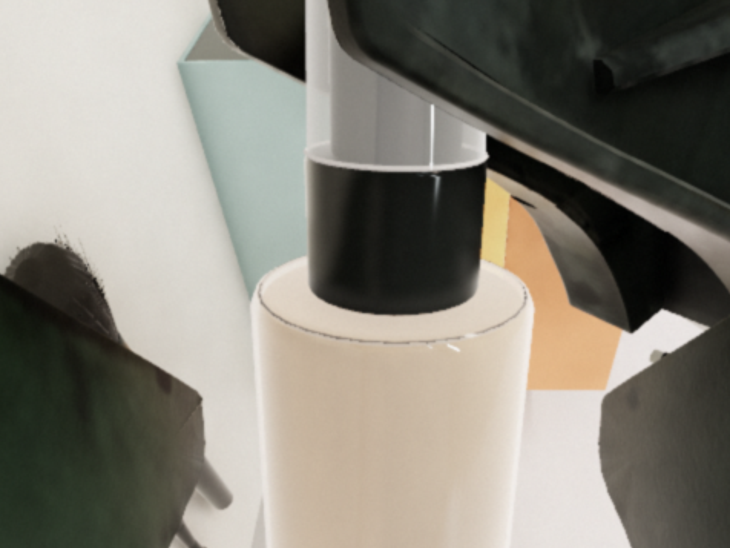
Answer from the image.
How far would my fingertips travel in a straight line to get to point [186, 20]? Around 25.5 centimetres.
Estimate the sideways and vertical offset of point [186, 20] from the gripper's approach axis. 10.0 centimetres left; 5.5 centimetres up.
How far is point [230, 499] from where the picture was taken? Around 31.5 centimetres.
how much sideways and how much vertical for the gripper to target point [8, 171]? 10.6 centimetres left; 1.5 centimetres up.
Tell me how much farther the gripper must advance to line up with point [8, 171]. Around 8.5 centimetres.
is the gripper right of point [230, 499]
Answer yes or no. Yes.
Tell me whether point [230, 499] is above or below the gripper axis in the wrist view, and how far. 16.3 centimetres down.
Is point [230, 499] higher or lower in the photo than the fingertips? Lower.
